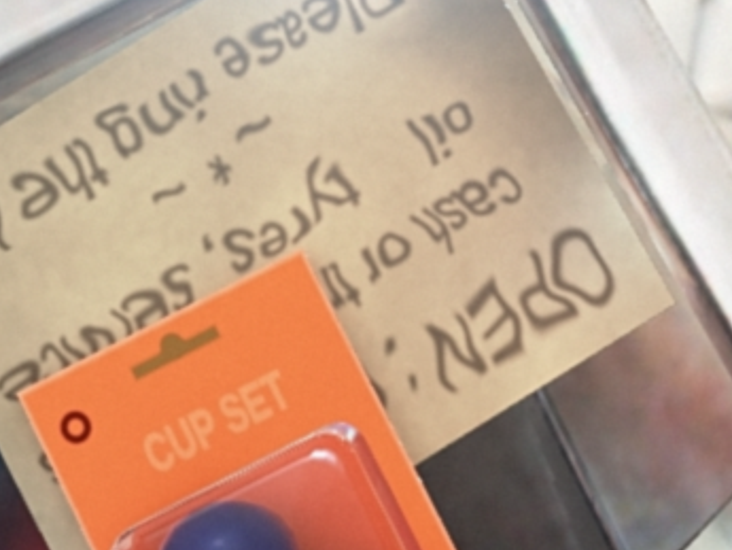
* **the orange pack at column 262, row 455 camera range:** 12 inches
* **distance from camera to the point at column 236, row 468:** 12 inches
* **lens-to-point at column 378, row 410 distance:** 12 inches
